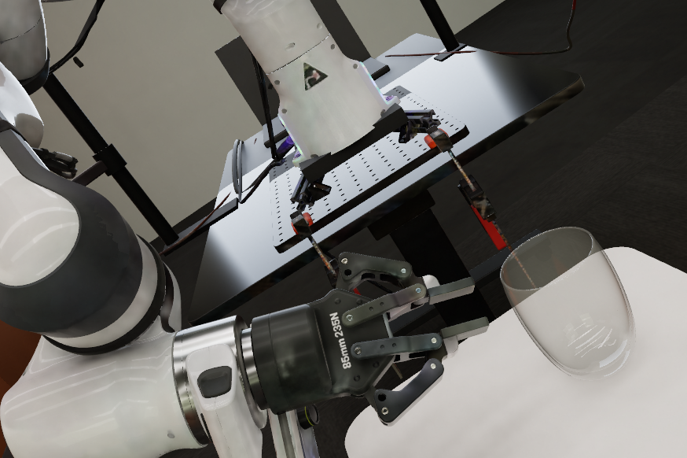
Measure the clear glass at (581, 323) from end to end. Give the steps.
Real size ≈ 12.8 cm
Opposite edges: (534, 236), (611, 376)
Apparent size = √((611 − 534)² + (376 − 236)²) = 160 px
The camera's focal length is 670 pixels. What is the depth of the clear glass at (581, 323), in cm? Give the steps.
Depth = focal length × real size / apparent size = 670 × 12.8 / 160 = 53.6 cm
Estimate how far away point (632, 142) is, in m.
2.275
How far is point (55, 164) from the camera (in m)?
0.623
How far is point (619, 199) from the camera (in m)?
2.018
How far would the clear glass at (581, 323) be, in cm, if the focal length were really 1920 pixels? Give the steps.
Depth = focal length × real size / apparent size = 1920 × 12.8 / 160 = 153.6 cm
